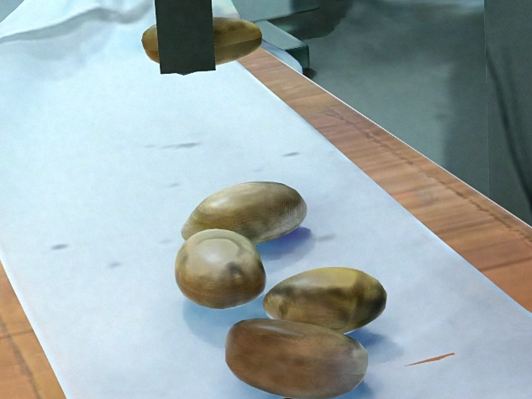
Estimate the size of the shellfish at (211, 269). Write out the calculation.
Physical span ~ 4.0 cm
Edges: (174, 269), (264, 269)
Span in the image = 264 - 174 = 90 px
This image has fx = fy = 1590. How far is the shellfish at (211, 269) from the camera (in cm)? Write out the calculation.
Depth = focal length * physical span / span in the image = 1590 * 4.0 / 90 = 70.7 cm
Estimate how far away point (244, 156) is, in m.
0.865
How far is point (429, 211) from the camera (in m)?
0.778
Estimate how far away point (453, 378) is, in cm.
61.2
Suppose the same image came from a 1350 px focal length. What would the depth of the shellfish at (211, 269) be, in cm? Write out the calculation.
Depth = focal length * physical span / span in the image = 1350 * 4.0 / 90 = 60.0 cm
